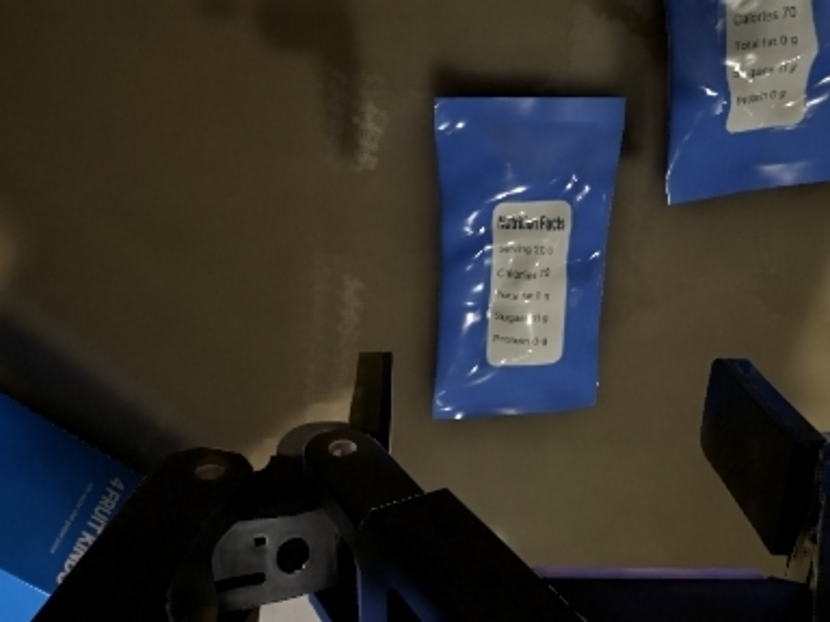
If the end effector should aim straight at the snack pouch near (517,154), what in-plane move is needed?
=> 0.2 cm left, 4.3 cm up
What planar nudge makes the fingers point straight at the surface at (474,55)?
=> 1.2 cm left, 6.7 cm up
Is the surface at (340,286) less than 3.8 cm from where the fingers end? Yes or no?
=> no
Is the snack pouch near (517,154) beyond where the jaws end up after a 2.7 cm advance along their pointing direction? Yes or no?
=> yes
